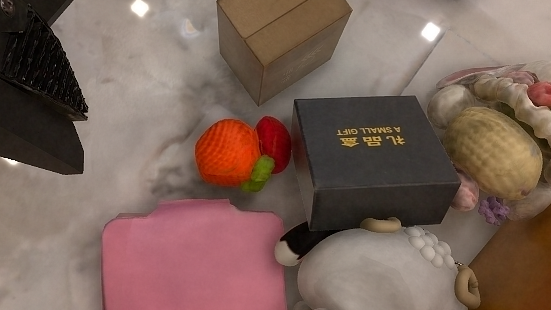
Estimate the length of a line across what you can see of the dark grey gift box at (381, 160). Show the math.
Actual size ≈ 8.0 cm
Opposite edges: (295, 165), (448, 157)
Apparent size = √((448 - 295)² + (165 - 157)²) = 153 px
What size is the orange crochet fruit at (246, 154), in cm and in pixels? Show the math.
Actual size ≈ 5.4 cm
Opposite edges: (195, 154), (291, 154)
Apparent size = 291 - 195 = 96 px
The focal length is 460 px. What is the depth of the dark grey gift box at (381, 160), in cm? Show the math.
Depth = focal length · actual size / apparent size = 460 · 8.0 / 153 = 24.1 cm
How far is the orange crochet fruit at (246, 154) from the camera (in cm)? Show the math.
Depth = focal length · actual size / apparent size = 460 · 5.4 / 96 = 25.9 cm
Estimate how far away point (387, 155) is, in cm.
23.2
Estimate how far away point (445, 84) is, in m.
0.28
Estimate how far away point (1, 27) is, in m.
0.12
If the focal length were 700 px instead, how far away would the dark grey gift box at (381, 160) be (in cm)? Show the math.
Depth = focal length · actual size / apparent size = 700 · 8.0 / 153 = 36.6 cm
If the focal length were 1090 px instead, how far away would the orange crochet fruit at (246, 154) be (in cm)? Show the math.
Depth = focal length · actual size / apparent size = 1090 · 5.4 / 96 = 61.3 cm
